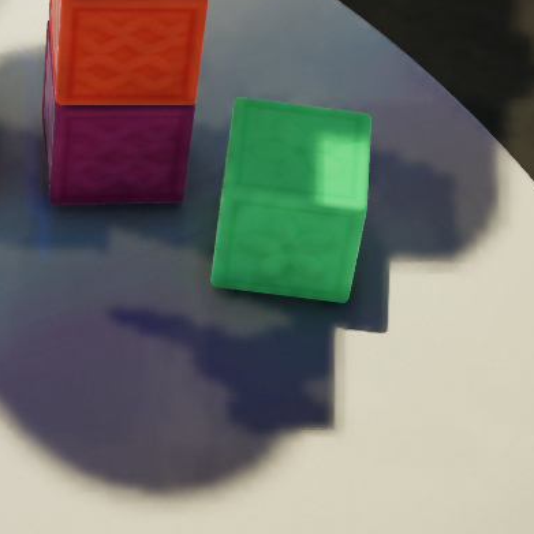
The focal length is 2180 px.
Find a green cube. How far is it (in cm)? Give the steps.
Location: (297, 165)
Edge pixels: (282, 294), (306, 105)
Apparent size = sqrt((306 - 282)**2 + (294 - 105)**2) = 191 px
Actual size ~ 7.4 cm
Distance from the camera = focal length * actual size / apparent size = 2180 * 7.4 / 191 = 84.5 cm
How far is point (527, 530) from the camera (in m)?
0.78
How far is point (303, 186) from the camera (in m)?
0.81
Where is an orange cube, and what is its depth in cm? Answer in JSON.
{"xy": [100, 26], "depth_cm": 80.1}
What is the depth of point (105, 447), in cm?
78.2
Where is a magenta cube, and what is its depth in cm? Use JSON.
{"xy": [160, 153], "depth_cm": 85.2}
